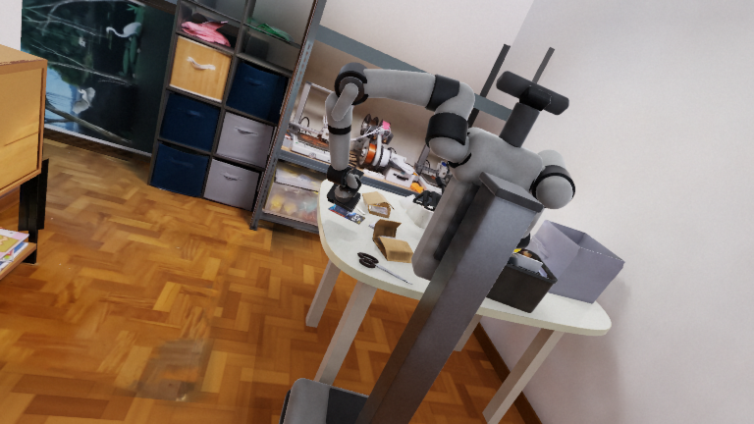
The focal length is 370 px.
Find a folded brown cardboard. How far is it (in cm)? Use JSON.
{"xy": [387, 229], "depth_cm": 140.2}
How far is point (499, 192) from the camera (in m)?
0.748
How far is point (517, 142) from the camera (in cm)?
87.0
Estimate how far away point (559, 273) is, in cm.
155.4
